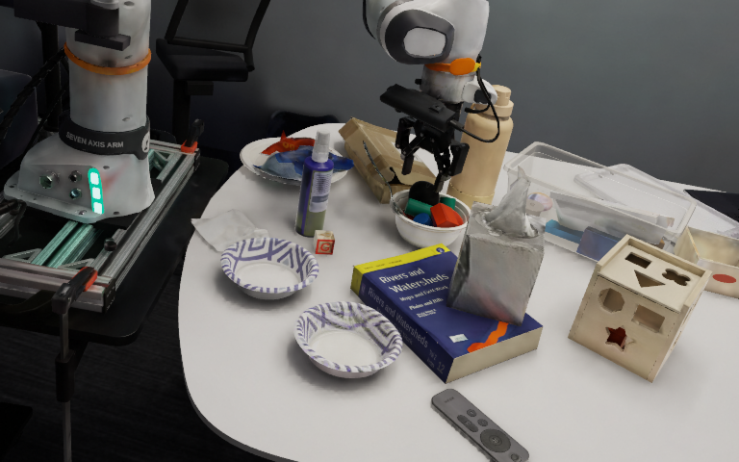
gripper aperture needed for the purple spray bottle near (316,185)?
roughly 0.050 m
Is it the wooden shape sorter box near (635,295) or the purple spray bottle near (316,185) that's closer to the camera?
Closer: the wooden shape sorter box
